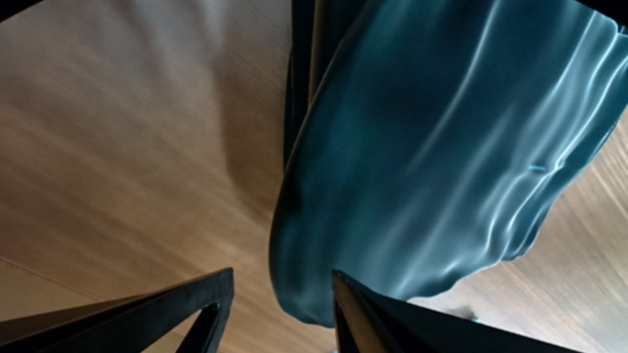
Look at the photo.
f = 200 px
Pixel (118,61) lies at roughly 15.9 centimetres from the camera.
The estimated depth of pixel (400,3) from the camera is 6.4 centimetres.
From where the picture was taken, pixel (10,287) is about 22.2 centimetres away.
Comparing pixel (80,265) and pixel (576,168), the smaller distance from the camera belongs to pixel (576,168).
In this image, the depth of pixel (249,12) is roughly 15.1 centimetres.
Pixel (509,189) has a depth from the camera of 15.1 centimetres.
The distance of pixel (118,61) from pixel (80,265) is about 25.3 centimetres.
